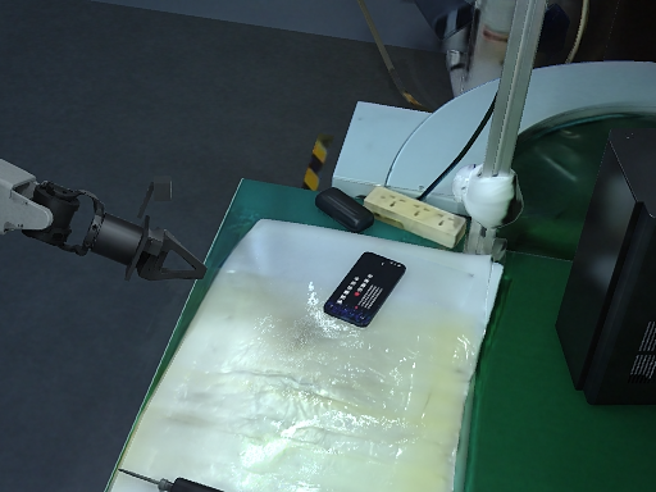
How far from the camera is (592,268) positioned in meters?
1.494

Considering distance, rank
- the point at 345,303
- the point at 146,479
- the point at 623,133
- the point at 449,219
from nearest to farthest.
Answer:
the point at 146,479
the point at 623,133
the point at 345,303
the point at 449,219

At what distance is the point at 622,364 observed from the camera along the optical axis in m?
1.488

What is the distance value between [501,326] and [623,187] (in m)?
0.361

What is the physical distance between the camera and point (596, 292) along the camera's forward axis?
147.8 centimetres

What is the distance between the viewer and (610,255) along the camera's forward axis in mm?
1424

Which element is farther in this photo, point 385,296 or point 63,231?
point 385,296

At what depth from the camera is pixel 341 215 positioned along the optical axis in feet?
5.805

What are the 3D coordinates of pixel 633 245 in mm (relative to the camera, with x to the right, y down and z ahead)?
(392, -1, 1371)

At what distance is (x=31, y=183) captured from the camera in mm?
1443

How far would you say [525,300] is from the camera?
1.707m

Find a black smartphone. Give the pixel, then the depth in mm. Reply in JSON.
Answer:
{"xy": [354, 294], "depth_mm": 1632}

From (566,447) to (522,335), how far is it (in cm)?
22.0

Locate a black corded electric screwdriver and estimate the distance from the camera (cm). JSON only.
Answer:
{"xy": [186, 487], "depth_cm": 131.7}

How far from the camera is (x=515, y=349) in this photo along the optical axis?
162.3cm

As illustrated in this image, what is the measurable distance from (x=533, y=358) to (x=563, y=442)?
0.161 m

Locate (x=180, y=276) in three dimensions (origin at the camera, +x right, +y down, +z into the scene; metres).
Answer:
(-0.201, 0.041, 1.453)

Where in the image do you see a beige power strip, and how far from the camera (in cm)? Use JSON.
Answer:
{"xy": [447, 226], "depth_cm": 175.2}

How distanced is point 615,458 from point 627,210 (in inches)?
14.00

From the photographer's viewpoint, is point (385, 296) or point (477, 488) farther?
point (385, 296)
